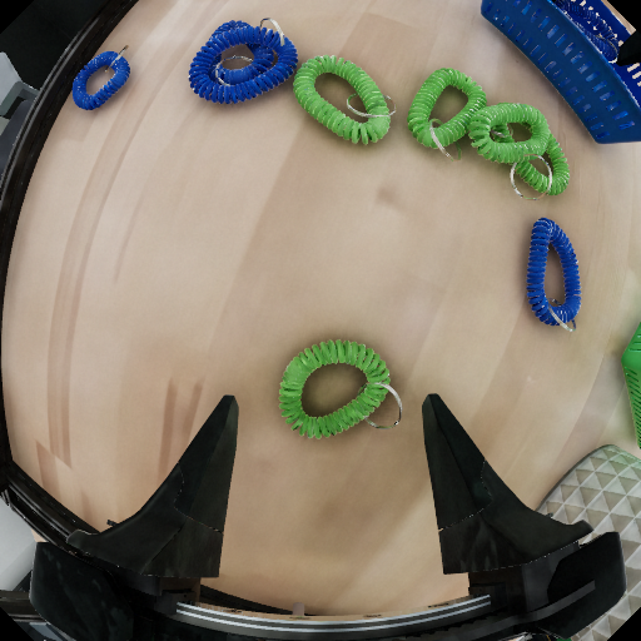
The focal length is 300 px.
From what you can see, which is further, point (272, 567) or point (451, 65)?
point (272, 567)

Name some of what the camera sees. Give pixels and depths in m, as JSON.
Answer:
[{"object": "blue ring", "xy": [571, 284], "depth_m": 0.123}, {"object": "green ring", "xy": [329, 422], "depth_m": 0.131}]

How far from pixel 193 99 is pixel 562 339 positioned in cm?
25.5

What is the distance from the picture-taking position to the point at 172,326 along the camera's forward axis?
137 mm

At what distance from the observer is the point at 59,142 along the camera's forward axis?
4.80 inches

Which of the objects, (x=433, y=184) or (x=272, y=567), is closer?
(x=433, y=184)

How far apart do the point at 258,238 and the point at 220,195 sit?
0.097ft

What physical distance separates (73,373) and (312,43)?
248 millimetres

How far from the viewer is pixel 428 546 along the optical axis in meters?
0.155

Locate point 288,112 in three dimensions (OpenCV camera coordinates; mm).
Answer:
(-16, -105, 123)

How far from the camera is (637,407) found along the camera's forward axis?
126 mm

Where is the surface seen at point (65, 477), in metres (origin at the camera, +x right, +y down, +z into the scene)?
(-0.208, 0.129, 0.153)

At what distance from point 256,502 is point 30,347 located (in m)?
0.193

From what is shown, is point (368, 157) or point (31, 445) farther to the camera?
point (31, 445)

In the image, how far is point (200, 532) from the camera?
0.232ft

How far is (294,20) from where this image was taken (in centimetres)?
11.3

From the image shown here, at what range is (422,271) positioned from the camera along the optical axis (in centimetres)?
13.3

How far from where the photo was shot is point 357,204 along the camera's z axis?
129mm
